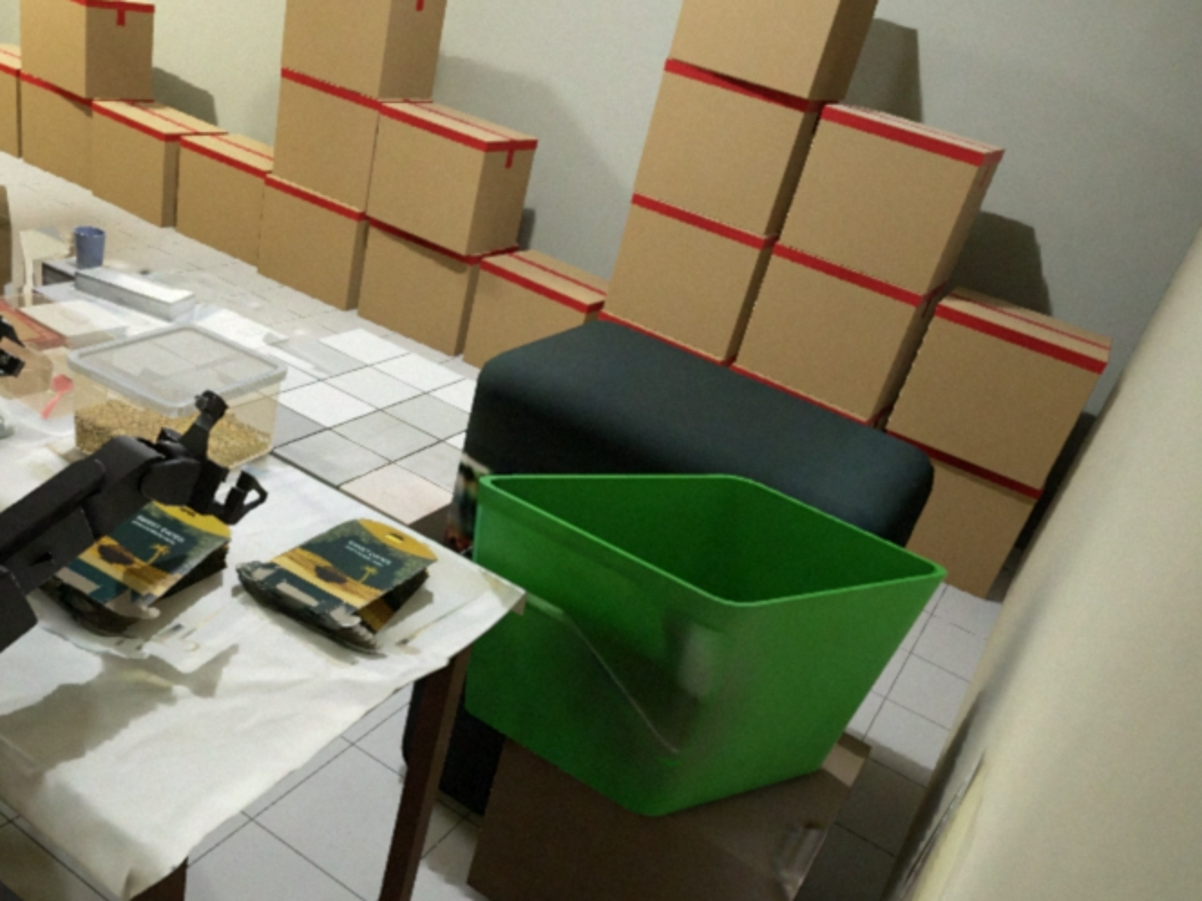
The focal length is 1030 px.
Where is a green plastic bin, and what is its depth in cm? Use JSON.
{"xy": [739, 657], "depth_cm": 149.1}
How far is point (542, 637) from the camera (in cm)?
161.6
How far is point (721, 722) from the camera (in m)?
1.58
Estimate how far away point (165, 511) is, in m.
1.39
